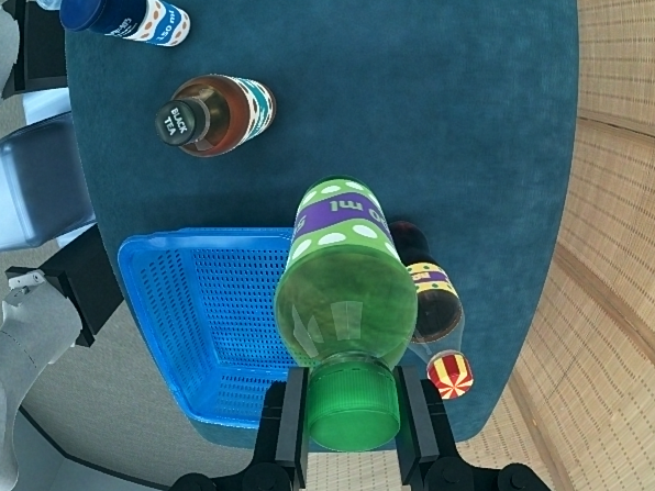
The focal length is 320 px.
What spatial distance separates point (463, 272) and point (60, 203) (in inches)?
28.33

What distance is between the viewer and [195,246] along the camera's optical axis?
306mm

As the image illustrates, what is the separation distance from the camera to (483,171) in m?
0.370

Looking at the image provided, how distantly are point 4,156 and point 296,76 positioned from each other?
504 millimetres

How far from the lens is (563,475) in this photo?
2.115ft

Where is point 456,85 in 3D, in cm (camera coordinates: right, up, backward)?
(15.1, 18.9, -32.3)

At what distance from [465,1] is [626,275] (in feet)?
2.896

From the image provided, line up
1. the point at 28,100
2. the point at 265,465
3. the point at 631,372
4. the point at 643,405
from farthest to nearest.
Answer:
the point at 28,100 > the point at 631,372 > the point at 643,405 > the point at 265,465

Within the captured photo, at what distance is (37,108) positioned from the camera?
2.051 feet

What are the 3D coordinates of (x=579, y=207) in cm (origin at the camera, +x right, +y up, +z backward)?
(88.6, 13.9, -88.0)

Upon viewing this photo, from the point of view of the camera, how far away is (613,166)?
709 millimetres

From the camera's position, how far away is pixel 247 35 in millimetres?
303

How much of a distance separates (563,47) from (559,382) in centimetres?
103.9

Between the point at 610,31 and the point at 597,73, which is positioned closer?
the point at 610,31

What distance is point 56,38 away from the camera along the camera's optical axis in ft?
1.091

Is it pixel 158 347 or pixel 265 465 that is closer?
pixel 265 465

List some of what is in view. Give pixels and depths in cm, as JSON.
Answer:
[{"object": "green bottle", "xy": [337, 310], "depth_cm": 11.2}, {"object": "blue basket", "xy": [134, 254], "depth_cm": 32.1}, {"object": "brown tea bottle", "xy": [232, 123], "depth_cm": 20.5}]

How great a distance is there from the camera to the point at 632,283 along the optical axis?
2.024ft
